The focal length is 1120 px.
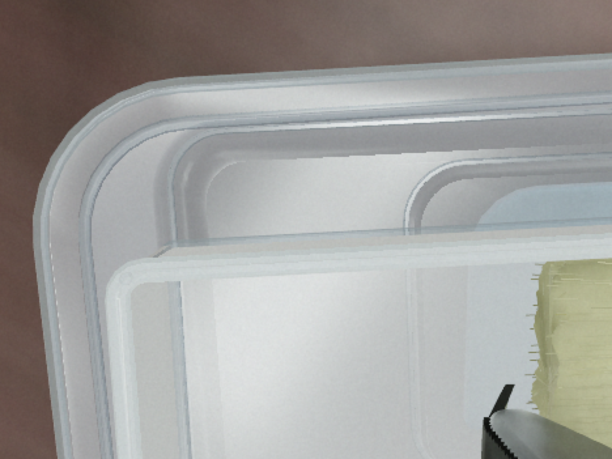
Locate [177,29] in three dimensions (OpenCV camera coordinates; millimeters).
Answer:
(-24, -38, 215)

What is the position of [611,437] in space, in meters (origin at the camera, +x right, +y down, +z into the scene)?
(0.031, 0.021, 0.113)

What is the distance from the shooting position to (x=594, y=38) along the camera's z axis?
21.4cm

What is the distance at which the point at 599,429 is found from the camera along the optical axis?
113mm

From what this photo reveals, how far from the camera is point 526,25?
0.214 meters

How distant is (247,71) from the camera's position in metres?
0.217

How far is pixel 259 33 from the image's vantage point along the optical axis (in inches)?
8.48

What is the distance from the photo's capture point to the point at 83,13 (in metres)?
0.215

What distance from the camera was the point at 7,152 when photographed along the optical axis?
22.0 cm

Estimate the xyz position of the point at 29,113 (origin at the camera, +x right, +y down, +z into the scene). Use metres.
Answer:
(-0.053, -0.022, 0.219)

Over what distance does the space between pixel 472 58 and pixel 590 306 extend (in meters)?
0.112

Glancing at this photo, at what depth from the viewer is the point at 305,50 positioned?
0.708 feet

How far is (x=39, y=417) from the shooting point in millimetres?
229

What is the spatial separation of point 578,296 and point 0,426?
0.500 ft

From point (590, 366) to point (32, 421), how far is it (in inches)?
5.80

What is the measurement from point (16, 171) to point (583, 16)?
0.113 metres
